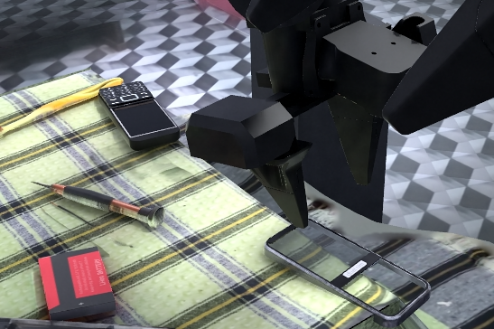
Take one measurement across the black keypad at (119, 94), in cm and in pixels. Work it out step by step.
Actual span ~ 4.7 cm
Endpoints: (102, 98), (148, 89)
Span in the image = sqrt((148 - 102)**2 + (98 - 89)**2) = 47 px
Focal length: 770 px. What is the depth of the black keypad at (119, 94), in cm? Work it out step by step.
Distance = focal length * actual span / span in the image = 770 * 4.7 / 47 = 77.0 cm
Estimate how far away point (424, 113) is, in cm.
22.0
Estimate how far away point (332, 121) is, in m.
1.01
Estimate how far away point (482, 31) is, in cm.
20.7
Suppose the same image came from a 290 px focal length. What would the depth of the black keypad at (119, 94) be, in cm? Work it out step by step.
Distance = focal length * actual span / span in the image = 290 * 4.7 / 47 = 29.0 cm
